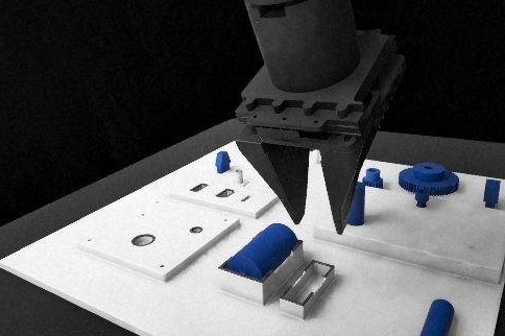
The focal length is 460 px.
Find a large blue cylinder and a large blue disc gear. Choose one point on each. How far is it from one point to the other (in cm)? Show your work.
Large blue cylinder: pixel (281, 242), depth: about 36.3 cm
Large blue disc gear: pixel (435, 176), depth: about 49.7 cm
Offset in the image plane: about 18.3 cm
Depth offset = 49.7 - 36.3 = 13.4 cm
Straight-line distance = sqrt(offset in the image plane^2 + depth offset^2) = sqrt(18.3^2 + 13.4^2) = 22.7 cm
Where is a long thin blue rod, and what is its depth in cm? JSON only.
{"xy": [436, 320], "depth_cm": 28.9}
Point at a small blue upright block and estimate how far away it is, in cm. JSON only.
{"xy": [224, 159], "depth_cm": 58.5}
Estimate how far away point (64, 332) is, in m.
0.332
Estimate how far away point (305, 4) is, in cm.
23.5
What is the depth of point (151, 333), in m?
0.316
